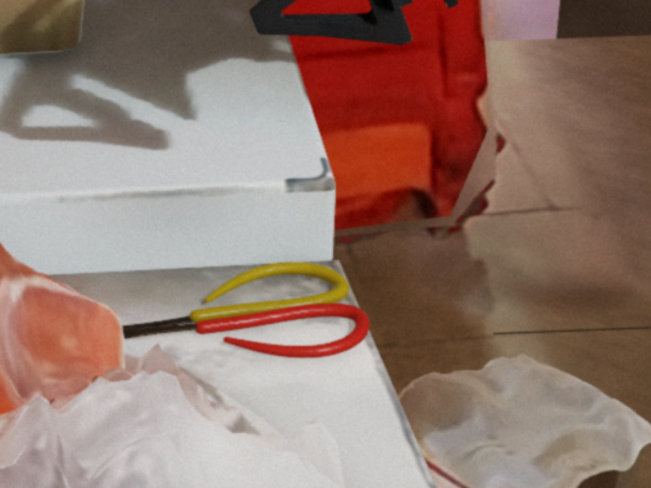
<question>What's the distance to the spot at 387,3 from the camera position?
[A] 0.59 m
[B] 1.10 m
[C] 0.32 m</question>
<answer>B</answer>
<question>The spot at 319,272 nearer to the lens than the spot at 467,50?
[A] No
[B] Yes</question>
<answer>B</answer>
<question>Which one is closer to the lens, the scissors at 278,308 or the spot at 483,439, in this image?
[A] the spot at 483,439
[B] the scissors at 278,308</question>
<answer>B</answer>
<question>The spot at 418,119 closer than the spot at 273,439?
[A] No
[B] Yes</question>
<answer>A</answer>
<question>does the spot at 64,331 sit further than 3 m away from the lens
[A] Yes
[B] No</question>
<answer>B</answer>
